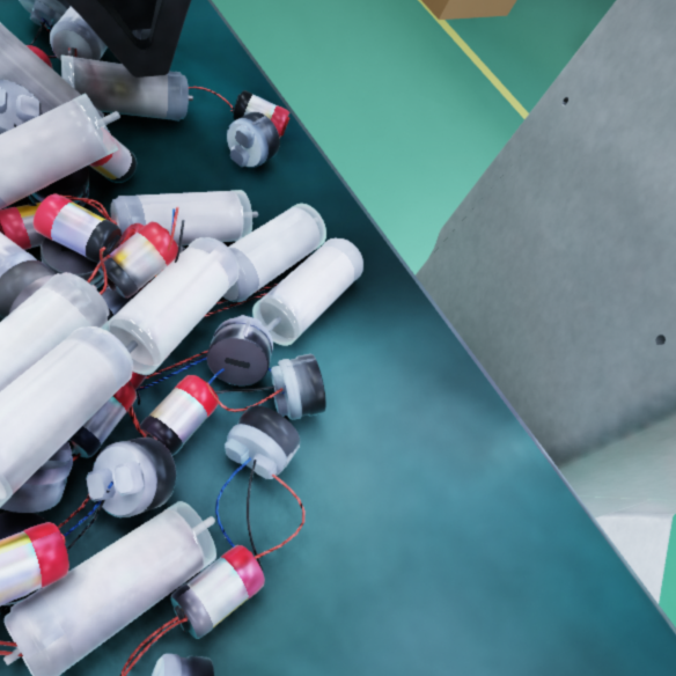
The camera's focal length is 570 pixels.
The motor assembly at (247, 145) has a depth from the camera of 25.1 centimetres.
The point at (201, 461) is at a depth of 19.1 centimetres.
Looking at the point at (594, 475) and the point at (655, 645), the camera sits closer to the point at (655, 645).
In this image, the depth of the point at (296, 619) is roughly 17.7 centimetres.
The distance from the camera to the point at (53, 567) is 13.7 centimetres.
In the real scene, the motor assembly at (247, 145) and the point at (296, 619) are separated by 19.1 centimetres, point to point.
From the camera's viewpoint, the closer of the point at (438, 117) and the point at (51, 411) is the point at (51, 411).
